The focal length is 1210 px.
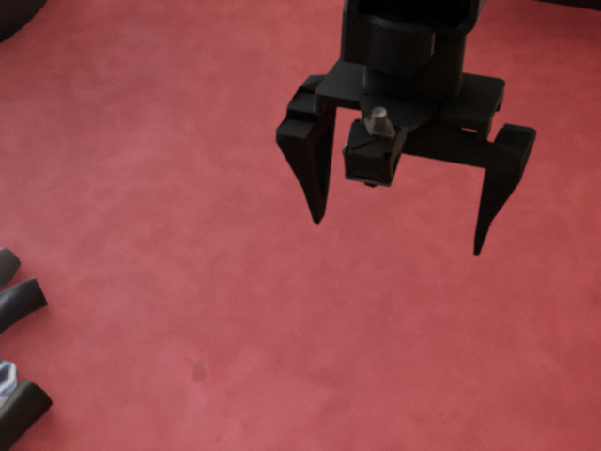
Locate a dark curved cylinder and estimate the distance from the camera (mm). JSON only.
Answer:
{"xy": [25, 298], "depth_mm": 831}

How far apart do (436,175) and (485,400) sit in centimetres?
19.0

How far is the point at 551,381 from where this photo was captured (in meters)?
0.781

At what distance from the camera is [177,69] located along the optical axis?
0.985m

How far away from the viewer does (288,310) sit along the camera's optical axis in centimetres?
83.2

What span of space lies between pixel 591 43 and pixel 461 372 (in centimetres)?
32.1

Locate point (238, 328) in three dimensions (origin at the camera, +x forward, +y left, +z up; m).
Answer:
(0.827, 0.043, -0.070)

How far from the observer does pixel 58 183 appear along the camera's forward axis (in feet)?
3.019

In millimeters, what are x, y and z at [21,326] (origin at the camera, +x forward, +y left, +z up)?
(843, 194, -70)

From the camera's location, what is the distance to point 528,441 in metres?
0.757

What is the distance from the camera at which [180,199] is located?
0.901 metres

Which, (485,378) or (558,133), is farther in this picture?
(558,133)

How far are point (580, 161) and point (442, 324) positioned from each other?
0.576ft

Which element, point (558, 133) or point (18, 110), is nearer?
point (558, 133)

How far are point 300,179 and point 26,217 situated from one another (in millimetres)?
261

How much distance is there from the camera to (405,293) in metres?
0.833

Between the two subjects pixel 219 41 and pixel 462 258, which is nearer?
pixel 462 258

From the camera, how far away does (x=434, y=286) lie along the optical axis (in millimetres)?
834
